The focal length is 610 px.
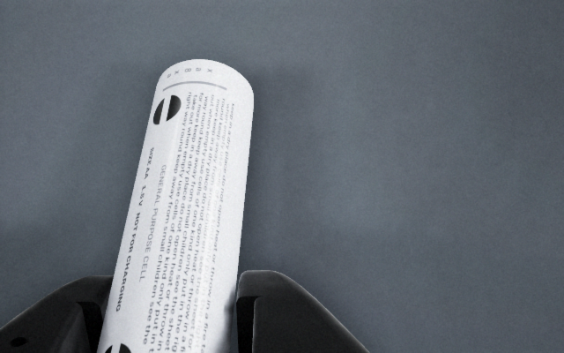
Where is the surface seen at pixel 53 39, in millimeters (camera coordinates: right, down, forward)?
(-42, -25, 113)

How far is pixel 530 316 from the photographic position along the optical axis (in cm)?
9.1

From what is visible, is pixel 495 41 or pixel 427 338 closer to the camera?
pixel 427 338

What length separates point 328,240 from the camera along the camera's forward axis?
96 millimetres

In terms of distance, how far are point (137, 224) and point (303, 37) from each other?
5.6cm

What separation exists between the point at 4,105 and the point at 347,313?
6.9cm

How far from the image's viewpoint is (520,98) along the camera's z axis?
0.11 m

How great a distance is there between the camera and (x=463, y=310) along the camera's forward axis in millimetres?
92

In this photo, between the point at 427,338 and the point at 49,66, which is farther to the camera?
the point at 49,66

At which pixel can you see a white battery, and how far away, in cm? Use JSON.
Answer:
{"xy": [161, 260], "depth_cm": 6.6}

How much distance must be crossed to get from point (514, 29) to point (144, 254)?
0.08 metres

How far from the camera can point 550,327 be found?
0.09 m

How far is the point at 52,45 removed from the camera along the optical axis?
0.11 metres

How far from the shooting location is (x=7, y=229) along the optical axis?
98 millimetres

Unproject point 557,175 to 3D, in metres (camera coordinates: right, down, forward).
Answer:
(0.045, 0.000, 0.101)

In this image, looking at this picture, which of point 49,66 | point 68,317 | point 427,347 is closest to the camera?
point 68,317

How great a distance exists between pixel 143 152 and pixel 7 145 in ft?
0.12

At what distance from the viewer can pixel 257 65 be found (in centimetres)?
11.0
